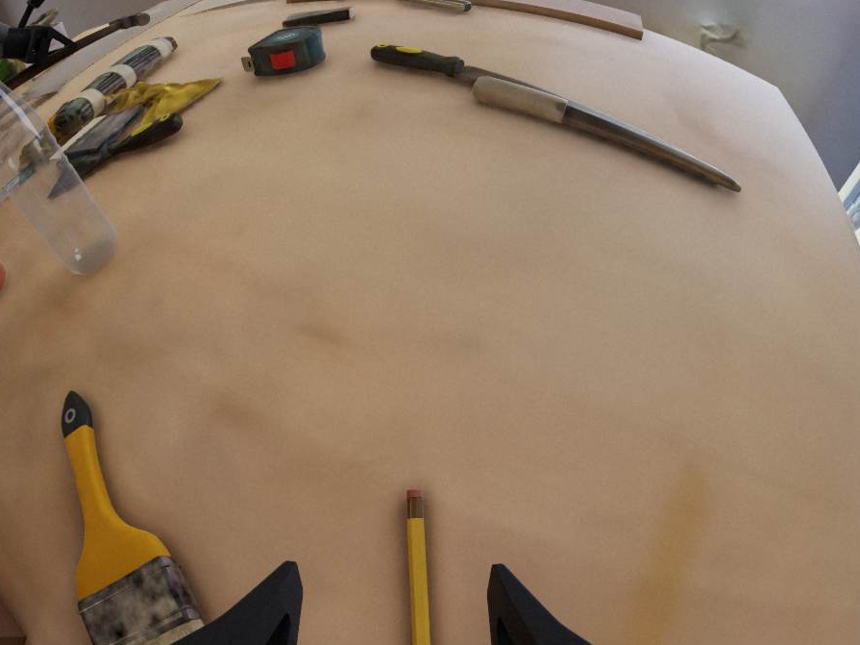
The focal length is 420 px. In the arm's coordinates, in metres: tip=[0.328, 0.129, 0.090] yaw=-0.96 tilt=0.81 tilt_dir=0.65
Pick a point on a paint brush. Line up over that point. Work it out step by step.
Paint brush: at (130, 568)
Where the gripper would land: (407, 570)
Gap right in the image ≈ -0.140 m
Gap up in the image ≈ -0.018 m
Image right, in the arm's axes = (cos(yaw), sin(yaw)) = (cos(-0.96), sin(-0.96)) = (0.574, -0.819)
Image up, in the arm's axes = (-sin(yaw), cos(yaw)) = (0.819, 0.574)
Move = gap right × image right + gap up × image up = -0.140 × (0.574, -0.819) + (-0.018) × (0.819, 0.574) = (-0.095, 0.104) m
New position = tip + move = (0.328, 0.129) + (-0.095, 0.104) = (0.233, 0.233) m
Length of the move = √((-0.095)² + 0.104²) = 0.141 m
Lined up to begin with (within 0.02 m)? 0.141 ≥ 0.02, so no
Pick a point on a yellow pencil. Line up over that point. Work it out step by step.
Yellow pencil: at (418, 634)
Where the gripper would land: (407, 570)
Gap right in the image ≈ 0.005 m
Gap up in the image ≈ -0.031 m
Image right, in the arm's axes = (cos(yaw), sin(yaw)) = (cos(-0.96), sin(-0.96)) = (0.574, -0.819)
Image up, in the arm's axes = (-sin(yaw), cos(yaw)) = (0.819, 0.574)
Move = gap right × image right + gap up × image up = 0.005 × (0.574, -0.819) + (-0.031) × (0.819, 0.574) = (-0.023, -0.022) m
New position = tip + move = (0.328, 0.129) + (-0.023, -0.022) = (0.305, 0.107) m
Length of the move = √((-0.023)² + (-0.022)²) = 0.032 m
Lined up to begin with (within 0.02 m)? 0.032 ≥ 0.02, so no
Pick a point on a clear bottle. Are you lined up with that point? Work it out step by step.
Clear bottle: at (62, 223)
Where the gripper would land: (407, 570)
Gap right in the image ≈ -0.256 m
Gap up in the image ≈ 0.192 m
Image right, in the arm's axes = (cos(yaw), sin(yaw)) = (cos(-0.96), sin(-0.96)) = (0.574, -0.819)
Image up, in the arm's axes = (-sin(yaw), cos(yaw)) = (0.819, 0.574)
Move = gap right × image right + gap up × image up = -0.256 × (0.574, -0.819) + 0.192 × (0.819, 0.574) = (0.010, 0.320) m
New position = tip + move = (0.328, 0.129) + (0.010, 0.320) = (0.338, 0.449) m
Length of the move = √(0.010² + 0.320²) = 0.320 m
Lined up (within 0.02 m)? 0.320 ≥ 0.02, so no
